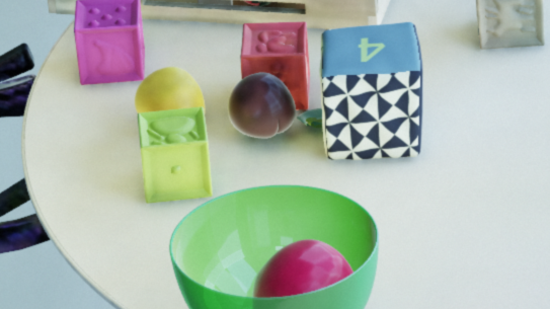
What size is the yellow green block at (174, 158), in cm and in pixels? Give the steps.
Real size ≈ 7.4 cm
Edge pixels: (170, 109), (179, 199)
Apparent size = √((179 - 170)² + (199 - 109)²) = 90 px
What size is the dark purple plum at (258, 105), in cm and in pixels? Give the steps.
Real size ≈ 5.5 cm
Edge pixels: (227, 105), (295, 105)
Apparent size = 295 - 227 = 68 px
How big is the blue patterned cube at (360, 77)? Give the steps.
Real size ≈ 10.9 cm
Edge pixels: (360, 26), (360, 160)
Apparent size = 160 - 26 = 134 px
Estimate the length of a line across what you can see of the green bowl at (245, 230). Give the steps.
Real size ≈ 14.5 cm
Edge pixels: (174, 272), (375, 272)
Apparent size = 375 - 174 = 201 px
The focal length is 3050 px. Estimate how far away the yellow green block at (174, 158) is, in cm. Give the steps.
Distance = focal length × real size / apparent size = 3050 × 7.4 / 90 = 250.8 cm
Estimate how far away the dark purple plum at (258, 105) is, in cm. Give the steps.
Distance = focal length × real size / apparent size = 3050 × 5.5 / 68 = 246.7 cm
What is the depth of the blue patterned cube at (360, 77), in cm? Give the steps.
Distance = focal length × real size / apparent size = 3050 × 10.9 / 134 = 248.1 cm
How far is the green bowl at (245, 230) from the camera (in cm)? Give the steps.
Distance = focal length × real size / apparent size = 3050 × 14.5 / 201 = 220.0 cm
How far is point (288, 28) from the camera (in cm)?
255.4
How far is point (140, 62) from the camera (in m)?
2.59
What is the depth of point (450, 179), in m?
2.43
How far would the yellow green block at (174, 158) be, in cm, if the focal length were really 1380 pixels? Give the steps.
Distance = focal length × real size / apparent size = 1380 × 7.4 / 90 = 113.5 cm
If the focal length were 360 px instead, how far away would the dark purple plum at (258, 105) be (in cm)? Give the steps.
Distance = focal length × real size / apparent size = 360 × 5.5 / 68 = 29.1 cm
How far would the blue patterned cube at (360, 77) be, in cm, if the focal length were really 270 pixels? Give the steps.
Distance = focal length × real size / apparent size = 270 × 10.9 / 134 = 22.0 cm
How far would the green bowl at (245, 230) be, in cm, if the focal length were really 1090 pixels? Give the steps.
Distance = focal length × real size / apparent size = 1090 × 14.5 / 201 = 78.6 cm
